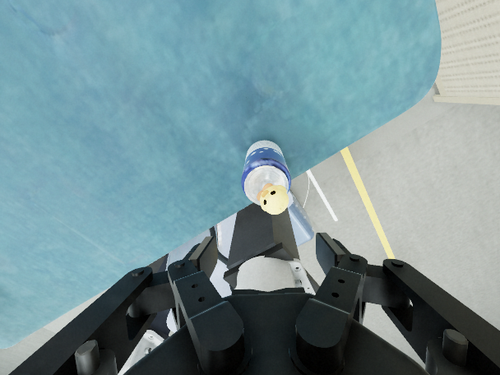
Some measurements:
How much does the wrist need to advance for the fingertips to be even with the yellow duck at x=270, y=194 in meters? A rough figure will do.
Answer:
Looks like 0.07 meters.
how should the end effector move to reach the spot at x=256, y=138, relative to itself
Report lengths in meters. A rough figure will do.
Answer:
About 0.01 meters to the left, 0.10 meters up and 0.19 meters forward.
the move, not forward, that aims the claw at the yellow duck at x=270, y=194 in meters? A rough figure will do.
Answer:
0.01 meters to the right and 0.03 meters up in the gripper's own frame.
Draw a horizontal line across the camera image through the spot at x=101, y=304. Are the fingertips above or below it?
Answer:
In the camera image, the fingertips are above the spot at x=101, y=304.
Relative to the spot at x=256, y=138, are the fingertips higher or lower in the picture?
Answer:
The fingertips are lower in the picture.
